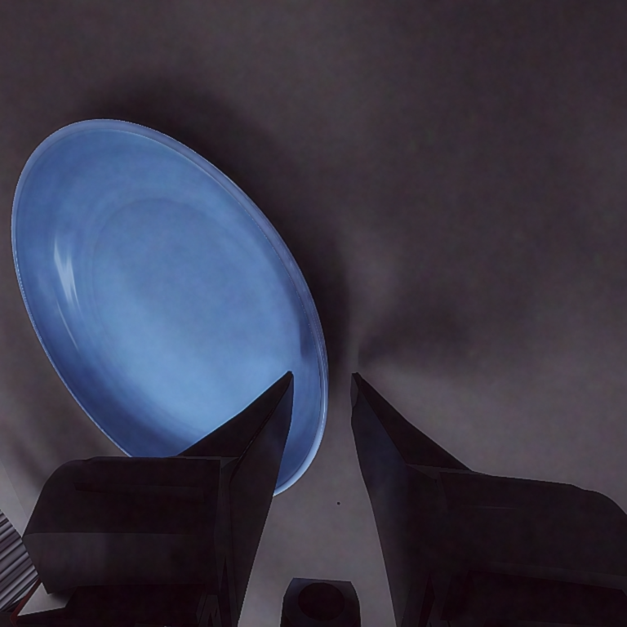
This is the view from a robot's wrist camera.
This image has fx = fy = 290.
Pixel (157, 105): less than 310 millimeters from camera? Yes.
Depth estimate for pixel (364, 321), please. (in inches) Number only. 4.9
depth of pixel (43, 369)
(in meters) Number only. 0.266
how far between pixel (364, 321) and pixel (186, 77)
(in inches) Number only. 4.9
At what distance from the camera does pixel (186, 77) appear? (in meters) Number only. 0.118
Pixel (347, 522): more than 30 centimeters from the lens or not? No.
